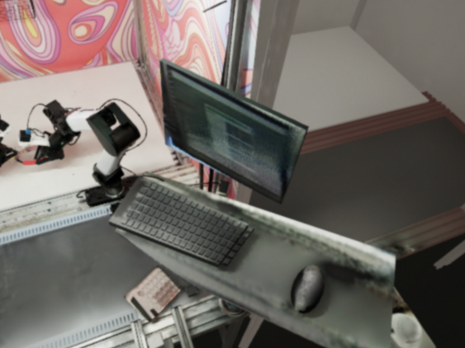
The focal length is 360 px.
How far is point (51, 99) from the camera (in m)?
1.607
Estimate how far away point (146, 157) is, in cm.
143.7
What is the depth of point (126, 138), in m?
0.998
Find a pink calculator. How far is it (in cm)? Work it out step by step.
Location: (156, 292)
Edges: (137, 310), (171, 276)
Span in the image = sqrt((171 - 137)**2 + (310 - 276)**2) = 48 px
True span ~ 14.0 cm
Depth = focal length * true span / span in the image = 360 * 14.0 / 48 = 105.0 cm
